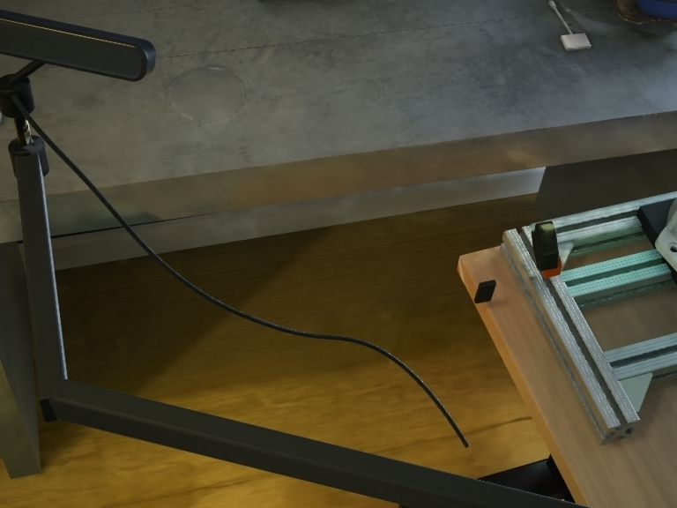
Prompt: Is pixel (413, 123) less than 2.2 ft away from where the picture was taken? (Y/N)
Response: N

Prompt: Please report the distance between the lens and the white rectangular block near (573, 42).
Response: About 5.3 ft

Prompt: Give the depth of pixel (636, 219) relative to the camera.
Response: About 4.3 ft

Prompt: Which is closer: pixel (419, 228), pixel (675, 94)?
Response: Pixel (675, 94)

Prompt: How long would a straight line from pixel (516, 343) to the white rectangular block near (573, 42) be?
Response: About 1.9 ft

Prompt: the camera and pixel (243, 366) less than 3 ft apart? (Y/N)
Response: N

Prompt: Would pixel (516, 343) be farther from the viewpoint than pixel (565, 38)? (Y/N)
Response: N

